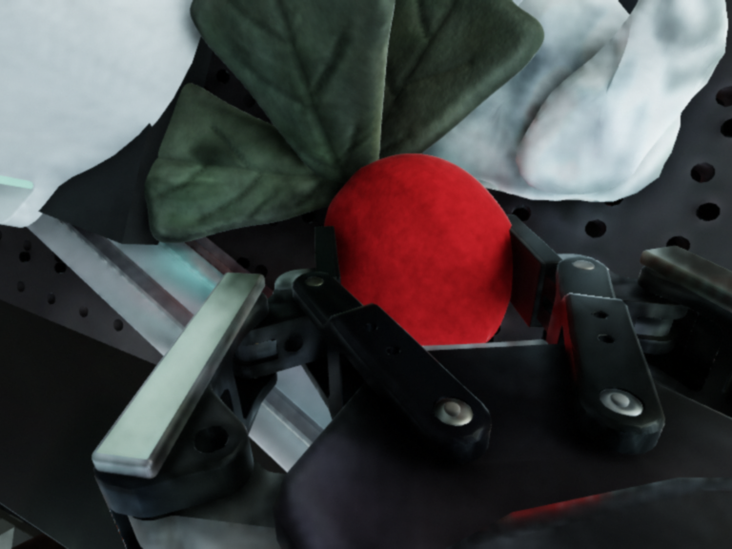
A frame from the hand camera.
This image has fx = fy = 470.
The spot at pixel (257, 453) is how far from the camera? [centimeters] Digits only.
23.2
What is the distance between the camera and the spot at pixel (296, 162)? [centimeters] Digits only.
17.4
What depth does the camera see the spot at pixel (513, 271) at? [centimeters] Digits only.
15.3
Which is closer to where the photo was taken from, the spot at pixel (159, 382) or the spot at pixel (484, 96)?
spot at pixel (159, 382)
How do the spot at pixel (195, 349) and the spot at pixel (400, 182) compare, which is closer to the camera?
spot at pixel (195, 349)
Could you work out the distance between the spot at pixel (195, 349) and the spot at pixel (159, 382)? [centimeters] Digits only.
1.0
